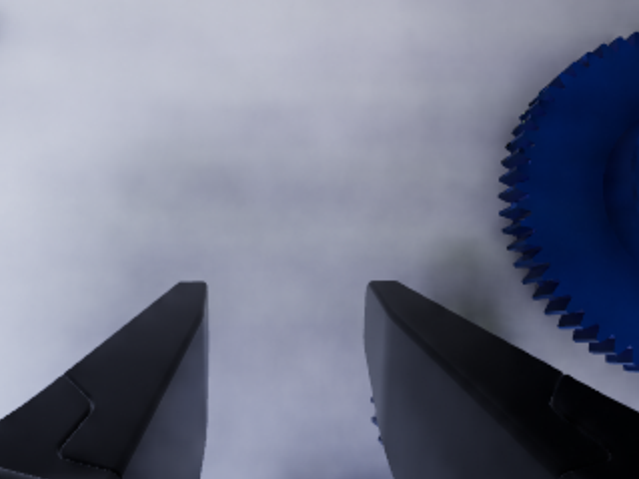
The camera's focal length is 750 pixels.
Q: What's the camera depth reading for pixel column 375, row 225 (centimeters)? Just the number.
A: 14.3
Q: I need to know if pixel column 197, row 133 is closer than 6.4 cm to the camera. (yes/no)
A: No
Q: Camera-to-pixel column 169, row 445 range (centimeters)? Just the number.
A: 7.4
Q: Estimate the camera's range to pixel column 261, row 291. In centimeters, please. Just the number.
A: 14.0
Q: Find the real distance, not the image one, between pixel column 375, row 225 and pixel column 261, row 291. In centimeters, please. Just the number.
A: 2.5
Q: Less than 30 cm between the lens and pixel column 457, row 103? (yes/no)
A: Yes
Q: how far pixel column 169, row 445 from pixel column 457, row 103
In centimeters, please. Just the number.
A: 9.6
Q: From this vantage point, how far off is pixel column 57, row 391 (centimeters)? Just the number.
A: 6.8
